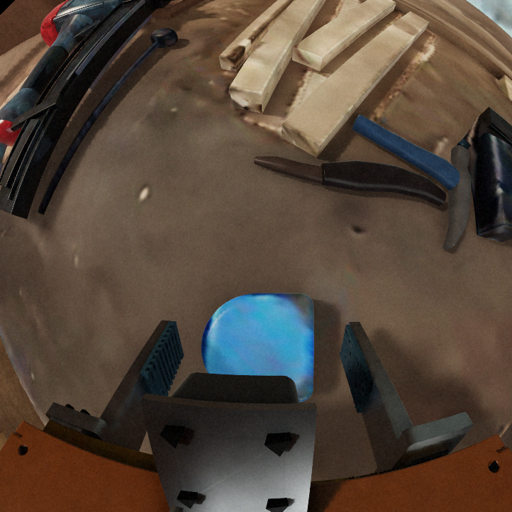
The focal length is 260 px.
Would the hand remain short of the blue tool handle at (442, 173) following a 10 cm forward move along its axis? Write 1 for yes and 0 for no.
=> 0
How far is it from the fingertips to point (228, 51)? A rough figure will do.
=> 26 cm
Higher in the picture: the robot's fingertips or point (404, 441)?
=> the robot's fingertips
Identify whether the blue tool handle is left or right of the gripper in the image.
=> right
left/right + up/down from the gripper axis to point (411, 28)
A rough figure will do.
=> right: 19 cm, up: 31 cm
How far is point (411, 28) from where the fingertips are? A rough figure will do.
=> 41 cm
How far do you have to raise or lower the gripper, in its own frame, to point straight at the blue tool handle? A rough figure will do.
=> up: 9 cm
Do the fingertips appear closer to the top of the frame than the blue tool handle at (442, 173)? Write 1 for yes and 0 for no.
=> 0
